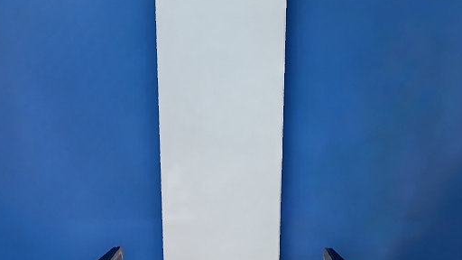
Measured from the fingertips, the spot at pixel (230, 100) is 55 mm away.
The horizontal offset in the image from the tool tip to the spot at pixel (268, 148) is 17 mm right.
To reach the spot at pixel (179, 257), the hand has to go left.
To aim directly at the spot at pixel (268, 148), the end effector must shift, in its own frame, up.
